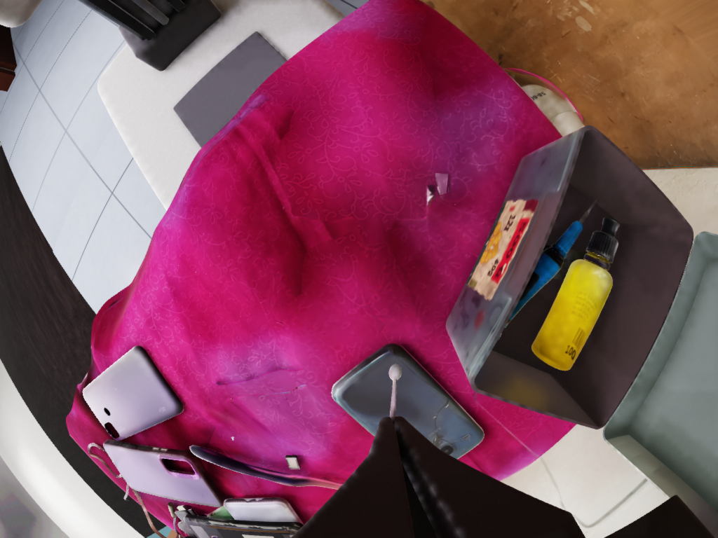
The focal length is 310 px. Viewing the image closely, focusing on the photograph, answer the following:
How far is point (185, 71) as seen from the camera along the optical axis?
41.8 cm

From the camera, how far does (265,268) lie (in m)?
0.21

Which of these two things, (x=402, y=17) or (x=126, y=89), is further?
(x=126, y=89)

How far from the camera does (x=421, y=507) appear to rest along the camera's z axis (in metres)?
0.07

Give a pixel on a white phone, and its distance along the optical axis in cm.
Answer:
[261, 505], 23.5 cm

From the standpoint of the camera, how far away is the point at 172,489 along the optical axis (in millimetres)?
247

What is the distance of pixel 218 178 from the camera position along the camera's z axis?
0.650 feet

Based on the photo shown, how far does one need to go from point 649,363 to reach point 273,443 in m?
0.29

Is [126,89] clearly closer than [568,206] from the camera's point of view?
No

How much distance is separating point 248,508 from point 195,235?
10.61 inches

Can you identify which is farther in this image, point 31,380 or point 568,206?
point 31,380

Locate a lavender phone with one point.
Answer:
(146, 472)

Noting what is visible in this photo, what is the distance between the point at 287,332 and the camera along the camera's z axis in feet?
0.70

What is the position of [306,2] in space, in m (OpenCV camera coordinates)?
(-0.091, -0.457, 0.390)

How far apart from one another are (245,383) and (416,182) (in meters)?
0.20

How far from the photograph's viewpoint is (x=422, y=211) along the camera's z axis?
19.5cm

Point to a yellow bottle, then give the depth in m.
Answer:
[594, 286], 0.156 m

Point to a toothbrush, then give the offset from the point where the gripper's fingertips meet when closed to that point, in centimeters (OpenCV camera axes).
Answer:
(279, 477), offset (-8.2, 12.6, 12.3)

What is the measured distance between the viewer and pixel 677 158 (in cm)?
26.3

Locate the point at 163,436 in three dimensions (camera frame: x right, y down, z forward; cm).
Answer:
(-20.3, 17.4, 24.4)

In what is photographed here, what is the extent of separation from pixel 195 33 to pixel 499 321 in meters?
0.63
